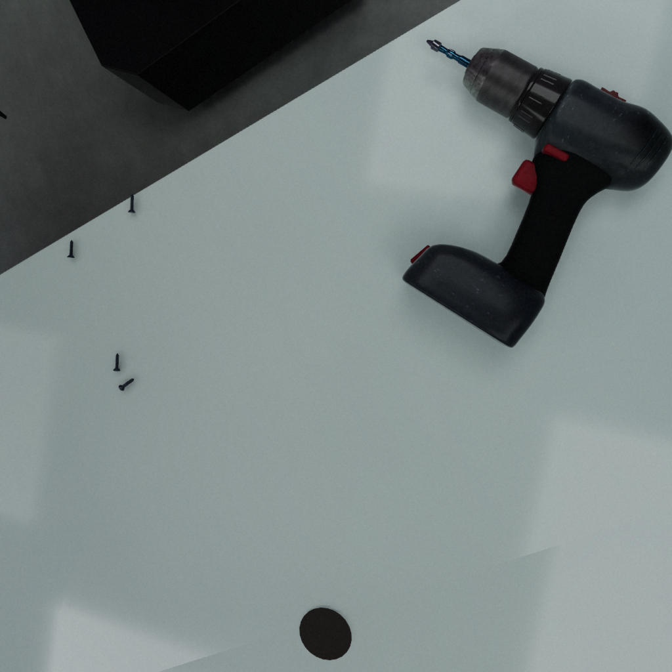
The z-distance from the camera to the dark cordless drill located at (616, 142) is 384 millimeters.
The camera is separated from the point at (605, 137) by 385 millimeters.
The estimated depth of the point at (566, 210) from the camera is 403 millimeters.
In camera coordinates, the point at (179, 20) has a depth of 1020 millimeters.
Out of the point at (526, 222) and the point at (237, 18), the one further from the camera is the point at (237, 18).
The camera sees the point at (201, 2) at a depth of 1007 millimeters.
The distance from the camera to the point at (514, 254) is 414 millimeters.
